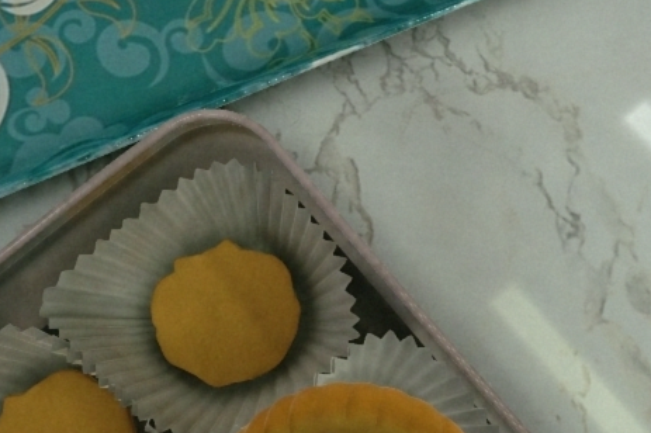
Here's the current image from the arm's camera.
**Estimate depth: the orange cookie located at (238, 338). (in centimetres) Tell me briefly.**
Looking through the camera, the orange cookie located at (238, 338) is about 16.8 cm away.

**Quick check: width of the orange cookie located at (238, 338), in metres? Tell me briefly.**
The estimated width of the orange cookie located at (238, 338) is 0.041 m.

